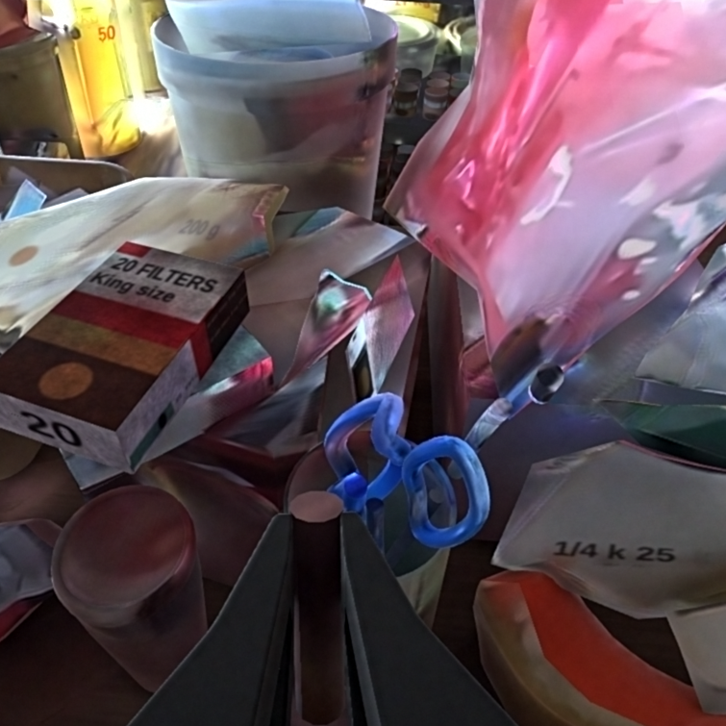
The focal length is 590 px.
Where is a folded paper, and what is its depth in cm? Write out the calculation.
Pixel: (262, 27)
Opposite edges: (179, 30), (367, 20)
Size in the image = √((367 − 179)² + (30 − 20)²) = 188 px
Actual size ≈ 13.5 cm
Depth = focal length × actual size ÷ size in the image = 590 × 13.5 ÷ 188 = 42.4 cm
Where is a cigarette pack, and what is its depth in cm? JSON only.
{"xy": [249, 378], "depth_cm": 23.9}
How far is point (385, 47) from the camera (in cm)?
37.3
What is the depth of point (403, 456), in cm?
18.0
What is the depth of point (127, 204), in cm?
34.1
